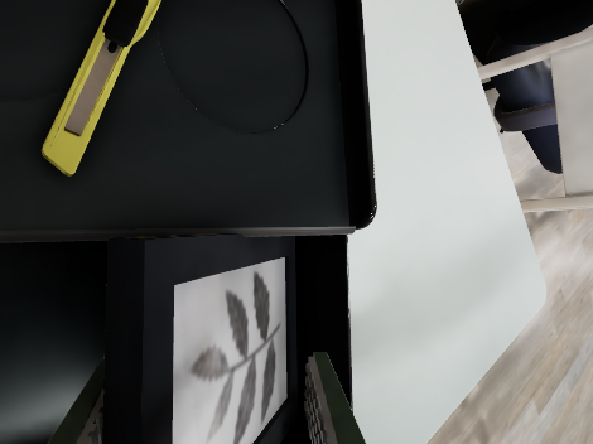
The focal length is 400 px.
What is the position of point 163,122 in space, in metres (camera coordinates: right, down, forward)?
(-0.057, -0.043, 0.154)

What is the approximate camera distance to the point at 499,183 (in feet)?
1.52

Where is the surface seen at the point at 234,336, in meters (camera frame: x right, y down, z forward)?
(-0.030, 0.047, 0.176)

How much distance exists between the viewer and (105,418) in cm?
11.4

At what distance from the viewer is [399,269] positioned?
352mm

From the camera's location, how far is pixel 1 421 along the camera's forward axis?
0.17 meters

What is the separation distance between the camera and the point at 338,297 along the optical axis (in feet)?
0.76

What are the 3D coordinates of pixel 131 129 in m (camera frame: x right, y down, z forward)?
(-0.067, -0.038, 0.146)

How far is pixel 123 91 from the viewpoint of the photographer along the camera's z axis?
0.473ft

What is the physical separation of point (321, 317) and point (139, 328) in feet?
0.47

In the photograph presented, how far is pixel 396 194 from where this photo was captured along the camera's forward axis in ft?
1.17

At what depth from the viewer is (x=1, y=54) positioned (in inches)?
4.72

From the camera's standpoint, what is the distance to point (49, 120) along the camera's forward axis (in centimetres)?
12.7

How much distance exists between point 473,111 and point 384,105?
14.3 centimetres
